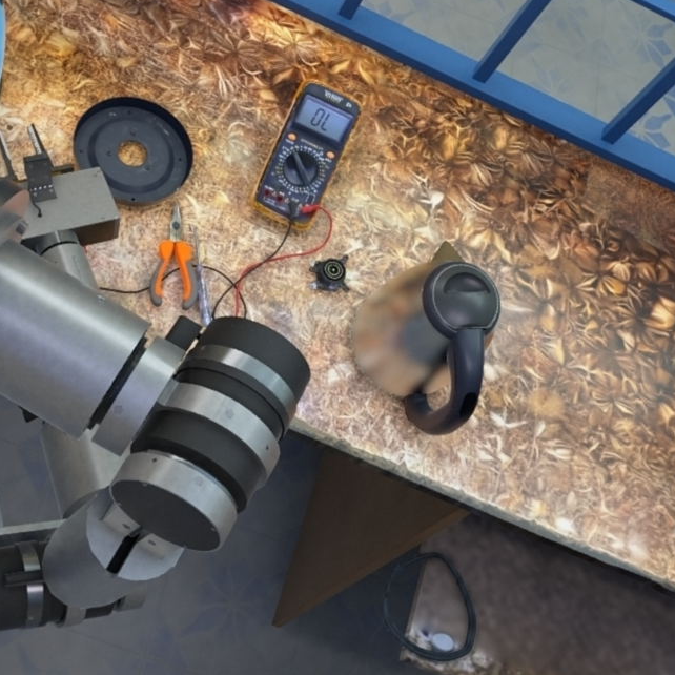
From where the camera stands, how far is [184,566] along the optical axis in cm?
246.8

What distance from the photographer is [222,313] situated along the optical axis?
1.586m

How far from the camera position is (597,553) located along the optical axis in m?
1.639

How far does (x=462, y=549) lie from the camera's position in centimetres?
191.2

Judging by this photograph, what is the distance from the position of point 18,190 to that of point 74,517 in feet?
0.918

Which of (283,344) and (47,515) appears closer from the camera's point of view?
(283,344)

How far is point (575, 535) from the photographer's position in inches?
64.50

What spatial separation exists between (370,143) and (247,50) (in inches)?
8.46

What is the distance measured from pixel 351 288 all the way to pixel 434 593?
1.645ft

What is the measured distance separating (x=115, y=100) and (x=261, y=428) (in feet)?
2.720

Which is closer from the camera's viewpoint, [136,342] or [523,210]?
[136,342]

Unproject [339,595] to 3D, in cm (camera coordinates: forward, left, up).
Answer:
(255.2, -0.3, -51.6)

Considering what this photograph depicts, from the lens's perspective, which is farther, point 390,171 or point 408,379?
point 390,171

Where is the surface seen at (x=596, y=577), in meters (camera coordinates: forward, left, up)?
(1.971, -0.402, -0.372)

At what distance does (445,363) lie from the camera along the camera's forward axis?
1.502 m

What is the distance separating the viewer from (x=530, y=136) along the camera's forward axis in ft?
6.133

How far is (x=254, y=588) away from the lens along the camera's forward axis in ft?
8.200
